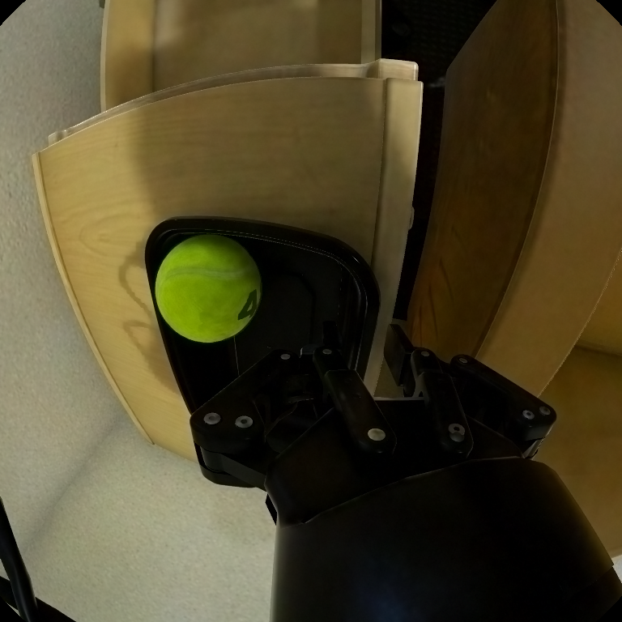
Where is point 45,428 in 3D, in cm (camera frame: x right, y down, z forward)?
(-45.7, 20.3, 32.2)

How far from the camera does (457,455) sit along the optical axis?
0.067m

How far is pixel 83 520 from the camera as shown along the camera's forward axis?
1.019ft

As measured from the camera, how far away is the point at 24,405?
284 millimetres

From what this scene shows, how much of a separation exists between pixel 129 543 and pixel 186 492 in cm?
15.0

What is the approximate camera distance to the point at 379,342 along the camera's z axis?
0.198 metres

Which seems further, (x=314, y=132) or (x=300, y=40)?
(x=300, y=40)

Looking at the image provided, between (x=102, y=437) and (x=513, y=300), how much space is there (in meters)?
0.711

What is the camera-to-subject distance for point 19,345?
0.277 m

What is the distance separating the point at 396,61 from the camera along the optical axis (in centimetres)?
11.7

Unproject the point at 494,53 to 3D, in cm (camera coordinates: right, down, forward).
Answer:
(20.5, -28.9, 18.6)

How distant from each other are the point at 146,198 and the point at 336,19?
0.927 feet

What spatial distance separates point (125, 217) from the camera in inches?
8.04

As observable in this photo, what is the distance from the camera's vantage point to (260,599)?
26.8 cm

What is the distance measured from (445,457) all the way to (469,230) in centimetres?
32.7

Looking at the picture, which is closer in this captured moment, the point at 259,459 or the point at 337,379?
the point at 259,459

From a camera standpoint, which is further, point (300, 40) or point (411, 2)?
point (411, 2)
